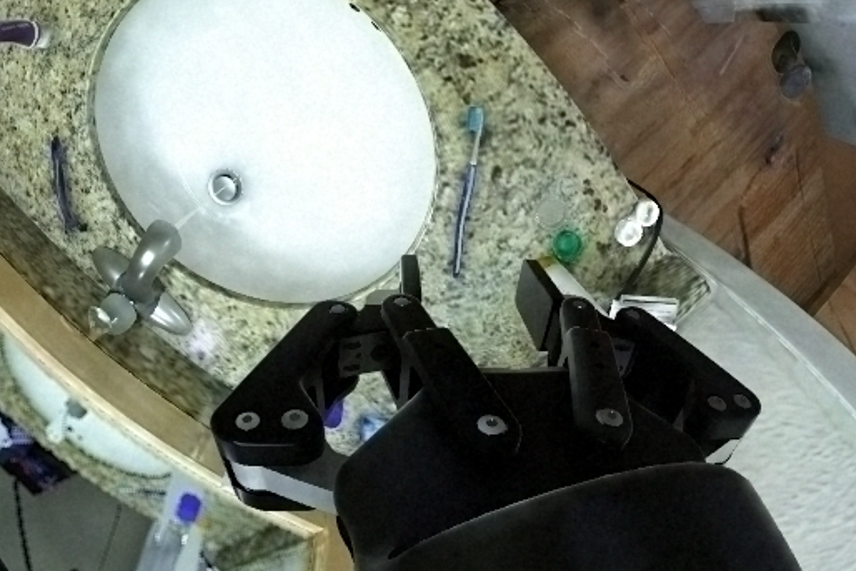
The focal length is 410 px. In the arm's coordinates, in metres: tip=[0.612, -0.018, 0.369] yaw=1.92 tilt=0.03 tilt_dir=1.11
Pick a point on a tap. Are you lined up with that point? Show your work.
Tap: pixel (157, 308)
Where the gripper would land: (416, 148)
Gap right in the image ≈ -0.307 m
Gap up in the image ≈ -0.170 m
Image right, in the arm's axes = (cos(yaw), sin(yaw)) = (cos(1.92), sin(1.92)) = (-0.342, 0.940)
Image up, in the arm's axes = (-sin(yaw), cos(yaw)) = (-0.940, -0.342)
Move = gap right × image right + gap up × image up = -0.307 × (-0.342, 0.940) + (-0.170) × (-0.940, -0.342) = (0.265, -0.230) m
Target = tip + move = (0.612, -0.018) + (0.265, -0.230) = (0.877, -0.248) m
Distance to move = √(0.265² + (-0.230)²) = 0.351 m
Lined up (within 0.02 m)? 0.351 ≥ 0.02, so no
